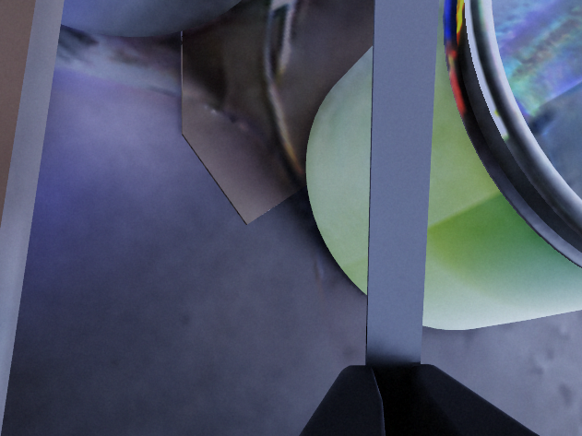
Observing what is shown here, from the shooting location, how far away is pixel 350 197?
0.663 meters

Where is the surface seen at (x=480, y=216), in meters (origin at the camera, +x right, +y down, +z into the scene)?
(0.104, -0.001, 0.555)

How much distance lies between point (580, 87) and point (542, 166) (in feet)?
1.019

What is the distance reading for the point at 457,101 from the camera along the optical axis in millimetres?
520

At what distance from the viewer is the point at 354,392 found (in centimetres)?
9.9

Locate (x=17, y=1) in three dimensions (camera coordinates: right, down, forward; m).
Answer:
(-0.083, -0.066, 0.312)

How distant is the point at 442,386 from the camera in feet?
0.332

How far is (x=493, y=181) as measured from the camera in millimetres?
518

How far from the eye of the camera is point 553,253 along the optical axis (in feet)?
1.768

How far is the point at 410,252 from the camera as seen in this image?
0.106 metres

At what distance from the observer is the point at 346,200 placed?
2.196 feet

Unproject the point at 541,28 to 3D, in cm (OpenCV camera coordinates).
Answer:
(18.6, -14.0, 74.8)

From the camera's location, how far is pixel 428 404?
0.316 ft
